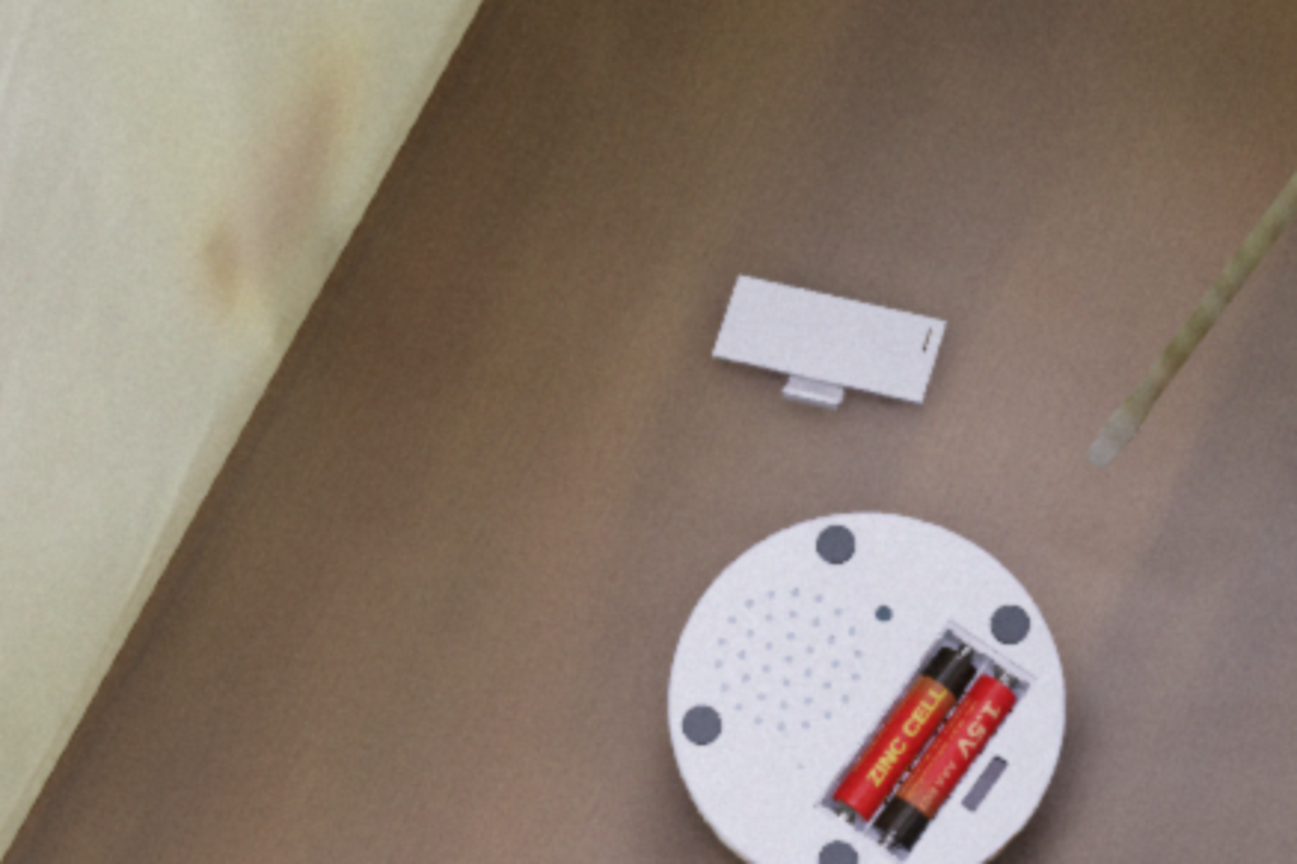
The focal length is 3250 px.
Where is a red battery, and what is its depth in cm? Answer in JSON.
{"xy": [945, 749], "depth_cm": 72.6}
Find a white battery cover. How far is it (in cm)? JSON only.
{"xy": [752, 334], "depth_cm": 80.3}
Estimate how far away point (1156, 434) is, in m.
0.787
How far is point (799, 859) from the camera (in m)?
0.721
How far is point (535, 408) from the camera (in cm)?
80.7
